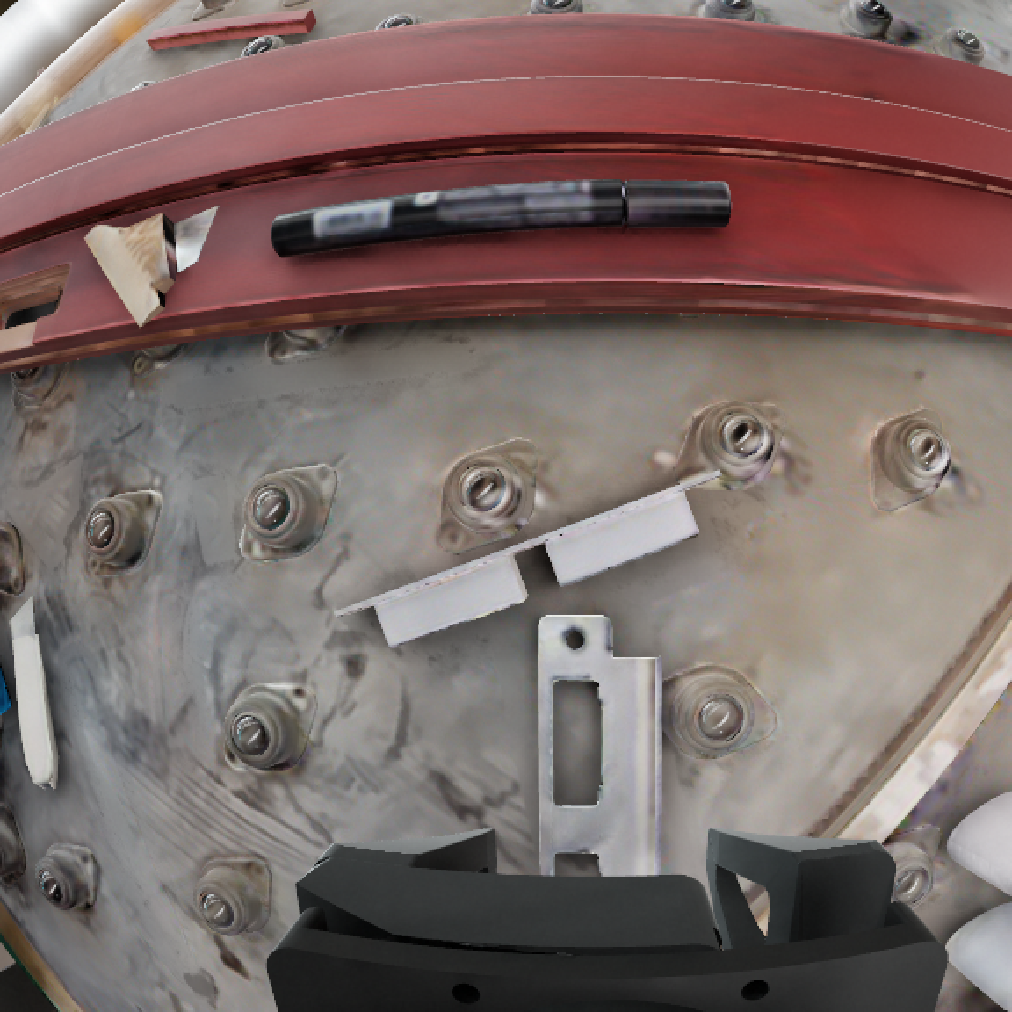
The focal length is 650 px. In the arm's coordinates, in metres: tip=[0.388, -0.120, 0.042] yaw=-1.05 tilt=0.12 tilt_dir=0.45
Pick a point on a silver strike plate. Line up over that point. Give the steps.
Silver strike plate: at (629, 763)
Going straight down, the gripper lands at: (600, 826)
Gap right in the picture ≈ 0.010 m
Gap up in the picture ≈ 0.022 m
Picture right, in the arm's axes = (cos(yaw), sin(yaw)) = (cos(-1.05), sin(-1.05)) = (0.498, -0.867)
Picture up, in the arm's axes = (-sin(yaw), cos(yaw)) = (0.867, 0.498)
Move = gap right × picture right + gap up × picture up = 0.010 × (0.498, -0.867) + 0.022 × (0.867, 0.498) = (0.024, 0.002) m
New position = tip + move = (0.388, -0.120) + (0.024, 0.002) = (0.412, -0.118) m
Distance to move = √(0.024² + 0.002²) = 0.024 m
Lined up already (within 0.02 m)? 0.024 ≥ 0.02, so no
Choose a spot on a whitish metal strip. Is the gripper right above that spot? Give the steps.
Whitish metal strip: at (396, 614)
Going straight down, the gripper lands at: (600, 826)
Gap right in the picture ≈ -0.062 m
Gap up in the picture ≈ 0.070 m
Picture right, in the arm's axes = (cos(yaw), sin(yaw)) = (cos(-1.05), sin(-1.05)) = (0.498, -0.867)
Picture up, in the arm's axes = (-sin(yaw), cos(yaw)) = (0.867, 0.498)
Move = gap right × picture right + gap up × picture up = -0.062 × (0.498, -0.867) + 0.070 × (0.867, 0.498) = (0.030, 0.089) m
New position = tip + move = (0.388, -0.120) + (0.030, 0.089) = (0.418, -0.031) m
Distance to move = √(0.030² + 0.089²) = 0.094 m
Lined up (within 0.02 m)? 0.094 ≥ 0.02, so no
